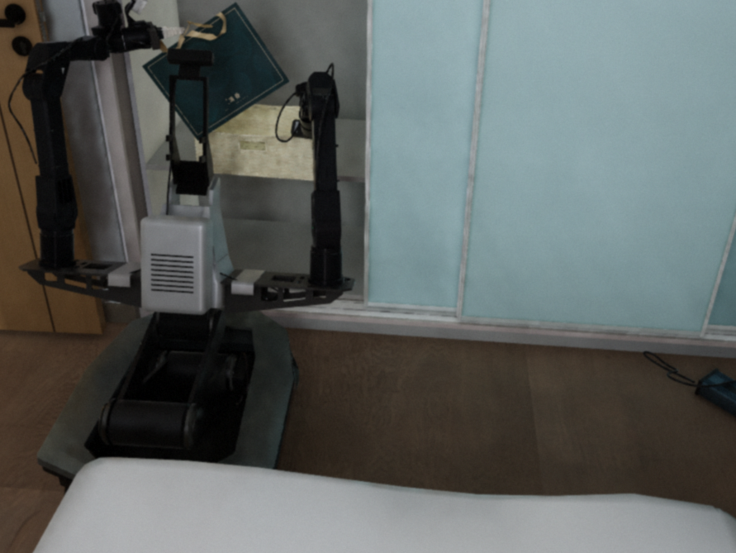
Compute the depth difference, pixel [511, 462] minus pixel [83, 522]. Measure in feet.
3.0 feet
Compute the depth difference, pixel [622, 240] minus pixel [311, 488]. Measure in feet.
3.5 feet
Compute the depth difference, pixel [671, 211] minus pixel [694, 6]. Measure in feet.
1.0 feet
I'm wondering how far the sliding door at [420, 126] is from pixel [694, 6]. Measure in feet.
2.6 feet
Checking: how far is the sliding door at [420, 126] from my camera right now, in feet?
7.3 feet
is the camera less than 20 feet away from pixel [7, 125]
Yes or no?
Yes
